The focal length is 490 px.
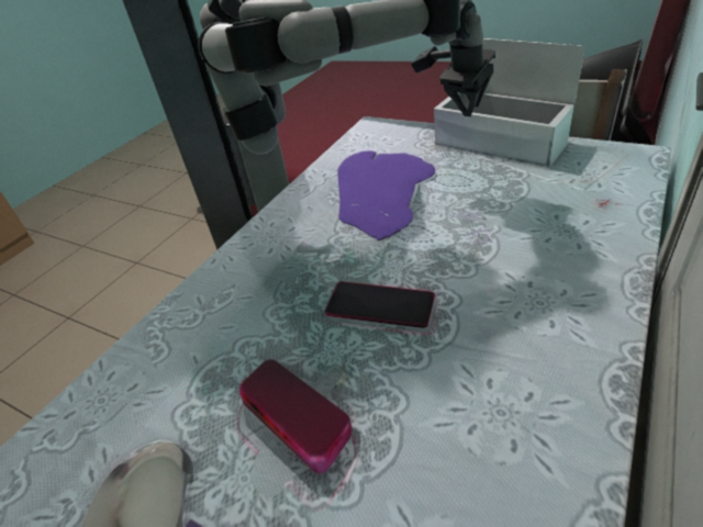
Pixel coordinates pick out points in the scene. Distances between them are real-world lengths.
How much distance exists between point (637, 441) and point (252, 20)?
83.4 cm

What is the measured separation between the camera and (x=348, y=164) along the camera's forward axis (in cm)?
117.3

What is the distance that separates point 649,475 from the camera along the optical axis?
54.6 cm

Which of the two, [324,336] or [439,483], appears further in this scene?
[324,336]

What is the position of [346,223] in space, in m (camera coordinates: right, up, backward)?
(-0.010, 0.082, -0.994)

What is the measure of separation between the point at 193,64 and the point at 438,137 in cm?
58.4

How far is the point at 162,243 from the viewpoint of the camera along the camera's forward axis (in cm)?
240.7

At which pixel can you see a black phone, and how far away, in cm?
(392, 310), 77.5 cm

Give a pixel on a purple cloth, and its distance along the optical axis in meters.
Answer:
(388, 210), 1.000 meters

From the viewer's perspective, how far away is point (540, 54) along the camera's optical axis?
1060mm

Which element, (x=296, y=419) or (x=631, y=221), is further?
(x=631, y=221)

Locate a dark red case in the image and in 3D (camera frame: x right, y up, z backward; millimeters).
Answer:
[313,445], at (-45, -218, -583)

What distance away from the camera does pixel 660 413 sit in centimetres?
56.9

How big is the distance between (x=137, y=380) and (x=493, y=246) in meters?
0.637

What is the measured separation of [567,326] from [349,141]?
78.2 cm

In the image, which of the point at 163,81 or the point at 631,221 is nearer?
the point at 631,221

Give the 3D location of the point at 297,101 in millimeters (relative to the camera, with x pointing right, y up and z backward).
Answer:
(-307, 916, -2744)

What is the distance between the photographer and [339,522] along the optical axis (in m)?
0.545

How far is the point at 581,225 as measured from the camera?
898 millimetres

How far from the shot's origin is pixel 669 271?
75.1cm
